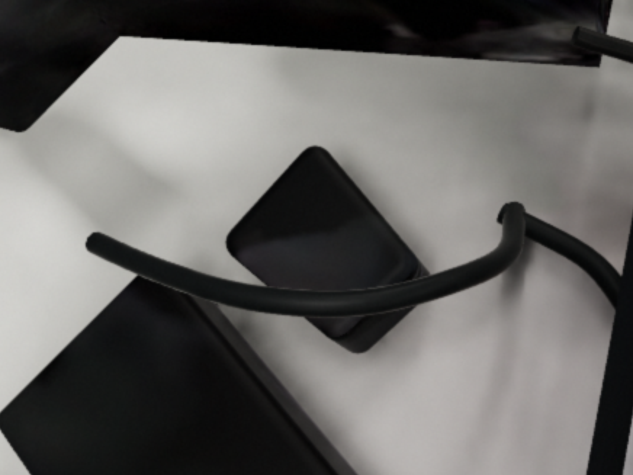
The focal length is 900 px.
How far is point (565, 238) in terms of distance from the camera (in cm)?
29.3

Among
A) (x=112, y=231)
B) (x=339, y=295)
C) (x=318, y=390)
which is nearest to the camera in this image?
(x=339, y=295)

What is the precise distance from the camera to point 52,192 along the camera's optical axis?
38.6cm

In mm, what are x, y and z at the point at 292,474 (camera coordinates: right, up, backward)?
(-7, -71, -272)

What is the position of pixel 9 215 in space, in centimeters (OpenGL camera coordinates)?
(-13.2, 0.9, -39.0)

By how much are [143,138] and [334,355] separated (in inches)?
5.08

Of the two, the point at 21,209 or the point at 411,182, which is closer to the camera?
the point at 411,182

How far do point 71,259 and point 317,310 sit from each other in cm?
15.9

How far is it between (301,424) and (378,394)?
34 mm

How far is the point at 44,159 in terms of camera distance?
39.4cm

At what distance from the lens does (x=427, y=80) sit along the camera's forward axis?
341 mm

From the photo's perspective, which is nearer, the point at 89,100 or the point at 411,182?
the point at 411,182

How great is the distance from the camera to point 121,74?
0.394m

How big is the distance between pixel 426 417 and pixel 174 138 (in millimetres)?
156

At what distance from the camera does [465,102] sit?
332mm

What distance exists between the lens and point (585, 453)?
279 millimetres

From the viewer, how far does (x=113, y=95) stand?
1.285 feet

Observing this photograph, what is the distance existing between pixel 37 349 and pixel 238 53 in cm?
14.5

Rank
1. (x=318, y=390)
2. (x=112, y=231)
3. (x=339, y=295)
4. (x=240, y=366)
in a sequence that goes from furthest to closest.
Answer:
(x=112, y=231) > (x=318, y=390) > (x=240, y=366) > (x=339, y=295)

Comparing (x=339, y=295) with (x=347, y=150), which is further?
(x=347, y=150)

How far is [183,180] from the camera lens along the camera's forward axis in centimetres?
36.5

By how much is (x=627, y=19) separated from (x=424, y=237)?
106 millimetres

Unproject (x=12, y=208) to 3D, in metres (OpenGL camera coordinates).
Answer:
(-0.131, 0.012, -0.391)
